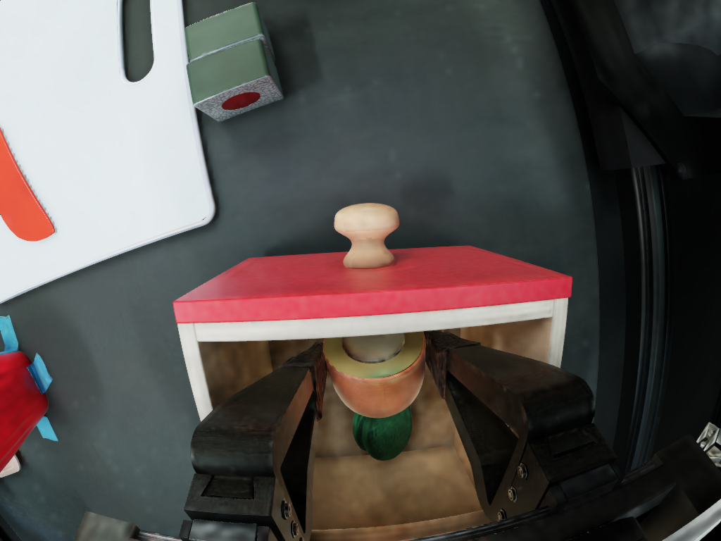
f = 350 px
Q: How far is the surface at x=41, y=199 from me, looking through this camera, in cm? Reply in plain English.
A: The surface at x=41, y=199 sits 16.0 cm from the camera.
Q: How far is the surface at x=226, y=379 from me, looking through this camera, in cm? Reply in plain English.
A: The surface at x=226, y=379 sits 10.7 cm from the camera.
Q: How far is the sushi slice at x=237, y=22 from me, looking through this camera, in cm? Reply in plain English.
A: The sushi slice at x=237, y=22 sits 12.5 cm from the camera.
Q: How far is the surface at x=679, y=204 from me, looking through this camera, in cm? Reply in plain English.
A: The surface at x=679, y=204 sits 19.0 cm from the camera.
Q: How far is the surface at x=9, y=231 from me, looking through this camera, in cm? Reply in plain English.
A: The surface at x=9, y=231 sits 16.1 cm from the camera.
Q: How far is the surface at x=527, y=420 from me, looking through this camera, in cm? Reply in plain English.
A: The surface at x=527, y=420 sits 6.6 cm from the camera.
